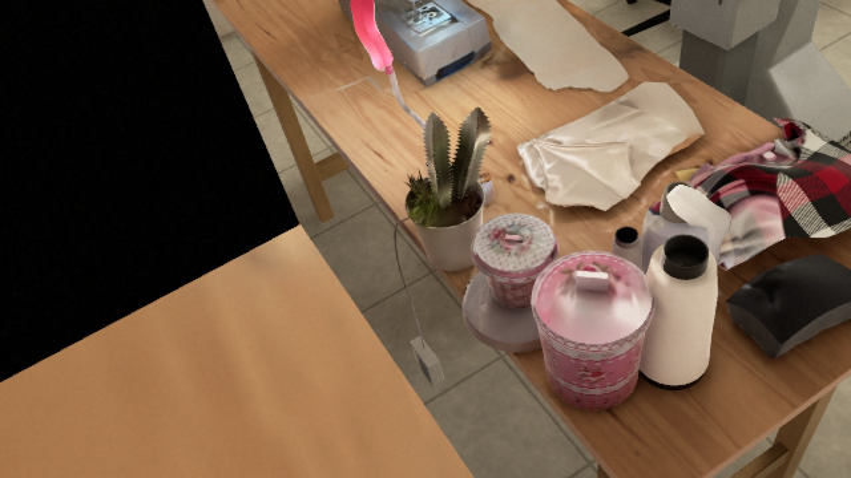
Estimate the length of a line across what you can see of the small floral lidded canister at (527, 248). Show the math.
Actual span ≈ 11.7 cm
Endpoints: (470, 248), (558, 248)
Span in pixels = 558 - 470 = 88 px
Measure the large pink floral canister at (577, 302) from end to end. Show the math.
Actual span ≈ 13.9 cm
Endpoints: (530, 302), (653, 302)
Span in pixels = 653 - 530 = 123 px
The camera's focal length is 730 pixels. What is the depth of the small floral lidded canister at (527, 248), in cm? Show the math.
Depth = focal length * actual span / span in pixels = 730 * 11.7 / 88 = 97.1 cm
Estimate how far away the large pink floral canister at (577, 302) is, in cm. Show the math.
Depth = focal length * actual span / span in pixels = 730 * 13.9 / 123 = 82.5 cm
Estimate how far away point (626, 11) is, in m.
2.859
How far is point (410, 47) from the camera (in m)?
1.419
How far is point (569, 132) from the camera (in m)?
1.277
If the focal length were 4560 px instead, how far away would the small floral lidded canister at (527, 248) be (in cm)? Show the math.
Depth = focal length * actual span / span in pixels = 4560 * 11.7 / 88 = 606.3 cm
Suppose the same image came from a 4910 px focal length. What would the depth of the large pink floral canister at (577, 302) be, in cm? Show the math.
Depth = focal length * actual span / span in pixels = 4910 * 13.9 / 123 = 554.9 cm
